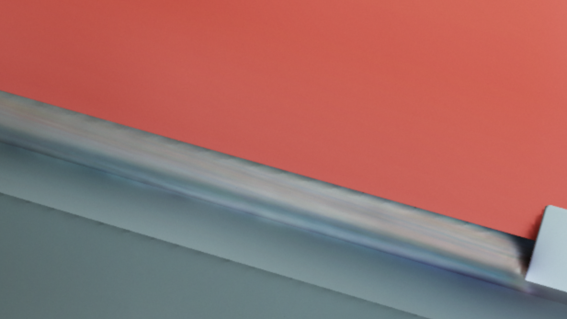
### Estimate depth: the spot at <85, 161>. (in feet)
9.2 ft

### please estimate depth for the spot at <187, 199>
(in feet)
9.1 ft

### How far is it from the spot at <328, 32> over to the spot at <72, 283>, in feet?
1.3 ft

### Give me the range from the camera to the spot at <328, 32>. (in feet)
8.7 ft

### Roughly how far is the spot at <85, 161> from the spot at <460, 253> in the actual scene, in feet?
1.1 ft

### how far the spot at <187, 199> from the spot at <190, 287>
(in feet)
0.3 ft

